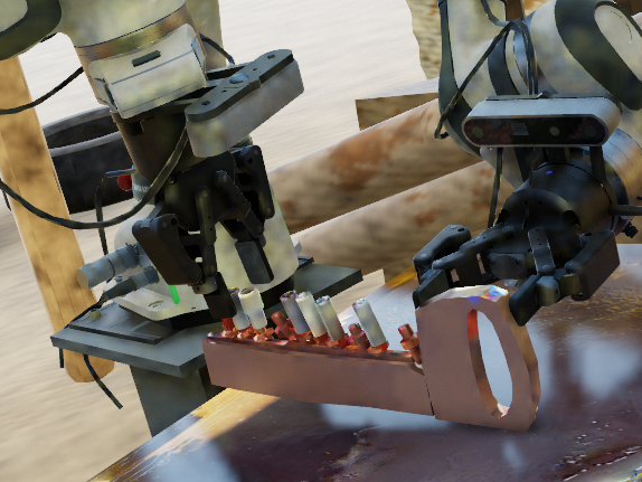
From the lens, pixel (215,196) is about 109 centimetres away.
Seen from the camera, the socket @ (291,303) lies at a depth of 108 centimetres.
Measured from the camera, pixel (474,341) is 100 centimetres away.
Along the camera's viewing axis, pixel (272,349) is 112 centimetres out.
